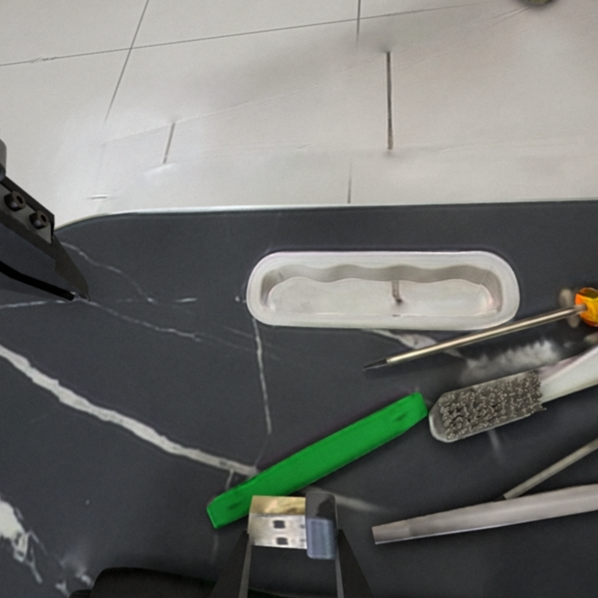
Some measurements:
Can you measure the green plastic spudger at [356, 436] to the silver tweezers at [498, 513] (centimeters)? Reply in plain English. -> From the green plastic spudger at [356, 436] to the silver tweezers at [498, 513] it is 5.1cm.
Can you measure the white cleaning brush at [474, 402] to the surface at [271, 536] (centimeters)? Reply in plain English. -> From the white cleaning brush at [474, 402] to the surface at [271, 536] it is 8.8cm.
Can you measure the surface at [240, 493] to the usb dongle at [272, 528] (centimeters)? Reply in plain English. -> From the surface at [240, 493] to the usb dongle at [272, 528] it is 6.3cm.
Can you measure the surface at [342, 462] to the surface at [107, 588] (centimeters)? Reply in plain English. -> From the surface at [342, 462] to the surface at [107, 588] it is 8.3cm.
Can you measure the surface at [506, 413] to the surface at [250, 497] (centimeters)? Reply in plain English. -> From the surface at [506, 413] to the surface at [250, 497] it is 9.6cm.
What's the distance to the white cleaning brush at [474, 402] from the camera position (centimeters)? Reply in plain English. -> The distance between the lens and the white cleaning brush at [474, 402] is 15.3cm.
